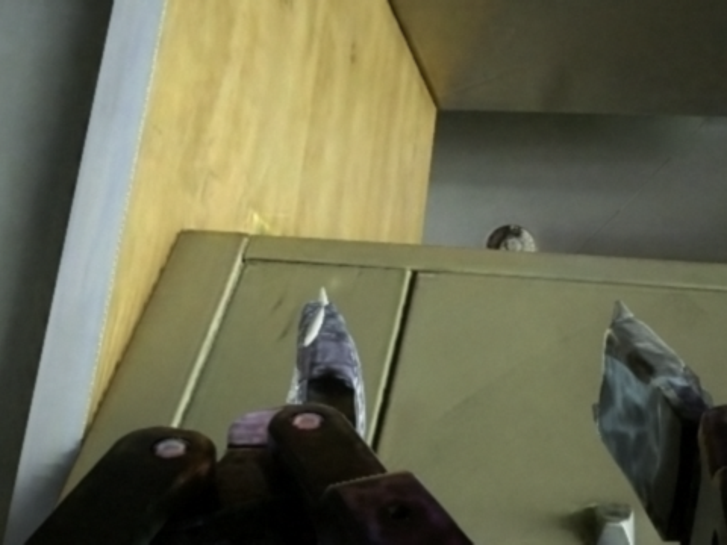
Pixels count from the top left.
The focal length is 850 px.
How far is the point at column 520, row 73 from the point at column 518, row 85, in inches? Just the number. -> 1.3
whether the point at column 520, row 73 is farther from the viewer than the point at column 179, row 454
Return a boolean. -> true
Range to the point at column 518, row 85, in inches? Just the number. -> 37.6
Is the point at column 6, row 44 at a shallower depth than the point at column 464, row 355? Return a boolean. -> false
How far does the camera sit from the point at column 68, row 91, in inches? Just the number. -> 17.2
